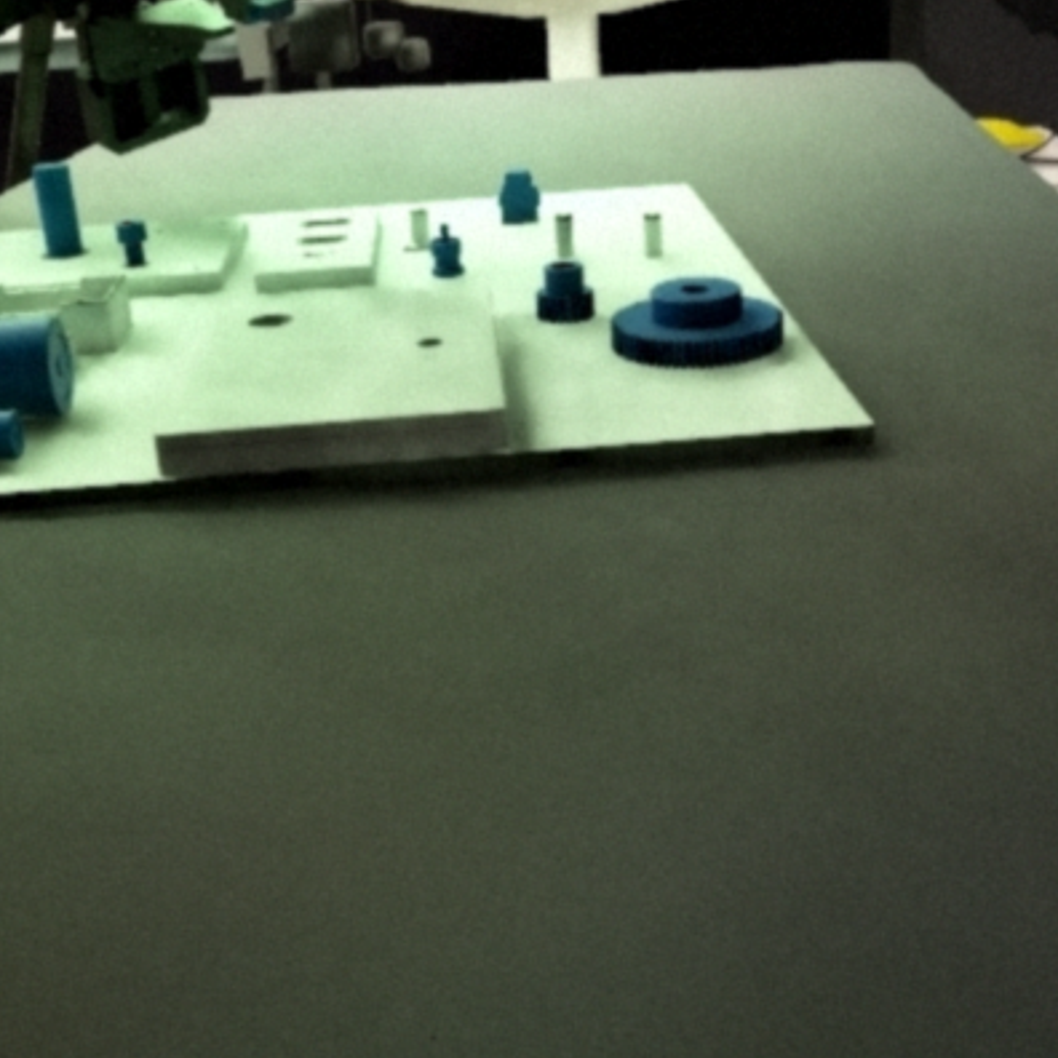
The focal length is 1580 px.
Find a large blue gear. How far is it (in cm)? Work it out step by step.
Position in the image: (709, 335)
Opposite edges: (611, 323), (782, 323)
Apparent size = 782 - 611 = 171 px
True size: about 6.0 cm
Distance from the camera = focal length * true size / apparent size = 1580 * 6.0 / 171 = 55.4 cm
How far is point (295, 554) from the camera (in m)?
0.436
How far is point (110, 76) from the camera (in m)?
0.755
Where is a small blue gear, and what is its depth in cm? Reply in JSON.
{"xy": [565, 303], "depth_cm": 60.0}
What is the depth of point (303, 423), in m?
0.472
